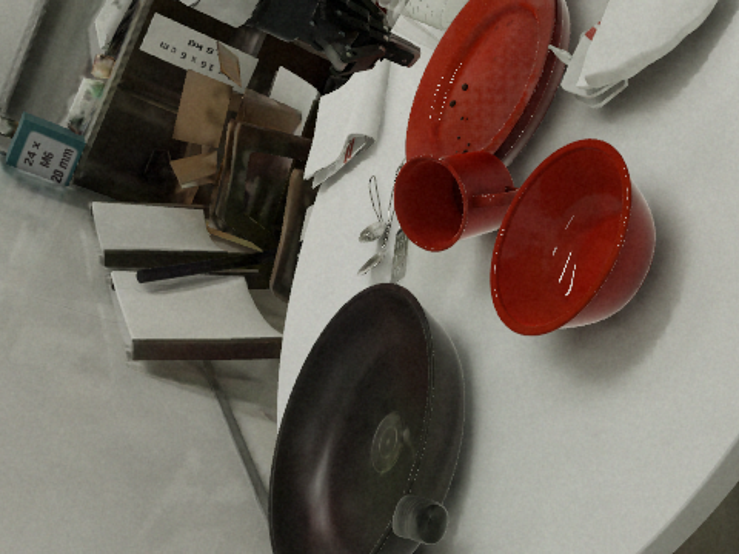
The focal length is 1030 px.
Tell me how much more distant the surface at [114, 488] is than the red mug near [428, 220]. Give it in cm. No need to be exact. Answer in JSON. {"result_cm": 53}
Range to the surface at [280, 199] in cm? No need to be exact. Answer in JSON. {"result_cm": 254}
Which is further into the scene, the white cloth near [601, 74] or the surface at [174, 276]? Answer in JSON. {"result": "surface at [174, 276]"}
what is distance between the black frying pan near [404, 367] and the white cloth near [601, 74]
Give it in cm. No need to be exact. Answer in JSON. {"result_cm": 38}
Can you tell how far the black frying pan near [404, 367] is from the camera in cm? No need to be exact. Answer in JSON. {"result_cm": 107}
